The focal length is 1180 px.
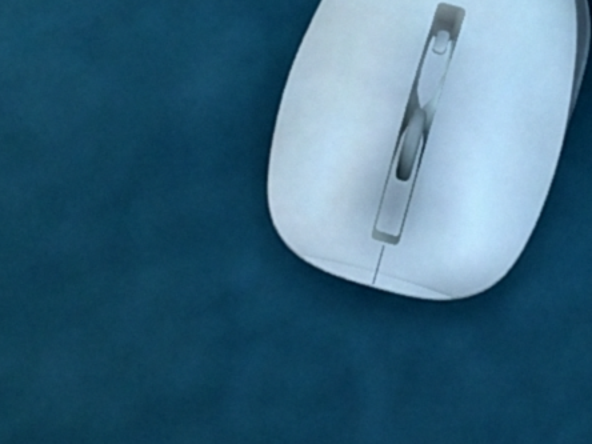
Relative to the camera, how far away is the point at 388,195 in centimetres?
23.9

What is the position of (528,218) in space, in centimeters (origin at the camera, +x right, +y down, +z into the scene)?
(4.8, -0.1, 24.2)

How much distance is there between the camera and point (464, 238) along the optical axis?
0.785 ft

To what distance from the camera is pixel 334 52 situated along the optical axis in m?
0.25

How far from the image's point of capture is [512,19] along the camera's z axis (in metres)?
0.24

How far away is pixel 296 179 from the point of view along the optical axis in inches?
9.69

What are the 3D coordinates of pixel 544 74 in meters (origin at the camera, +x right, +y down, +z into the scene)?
(0.052, -0.031, 0.243)

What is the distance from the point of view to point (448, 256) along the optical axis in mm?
240

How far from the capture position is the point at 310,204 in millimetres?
245

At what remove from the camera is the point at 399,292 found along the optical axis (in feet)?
0.79

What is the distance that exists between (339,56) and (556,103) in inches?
1.82

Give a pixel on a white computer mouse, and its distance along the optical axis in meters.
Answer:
[419, 91], 0.237 meters
